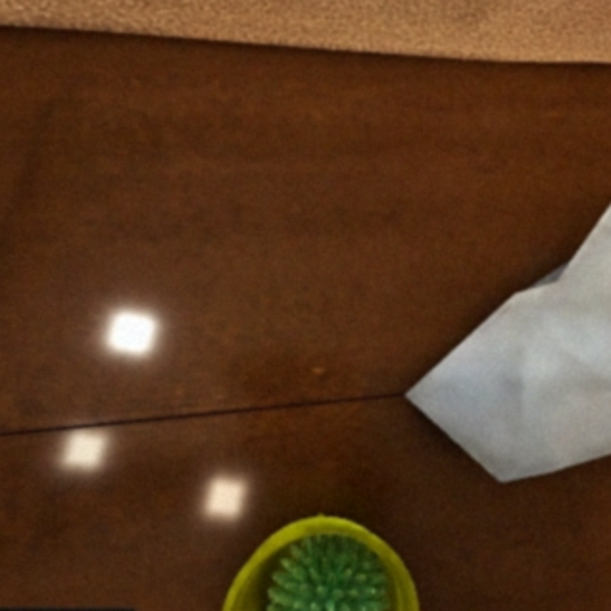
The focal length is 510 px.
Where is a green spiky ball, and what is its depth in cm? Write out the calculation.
Location: (333, 606)
Edges: (271, 604), (390, 604)
Apparent size = 390 - 271 = 119 px
True size ≈ 3.8 cm
Depth = focal length · true size / apparent size = 510 · 3.8 / 119 = 16.3 cm
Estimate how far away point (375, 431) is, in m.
0.195
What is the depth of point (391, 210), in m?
0.210
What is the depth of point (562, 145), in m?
0.228
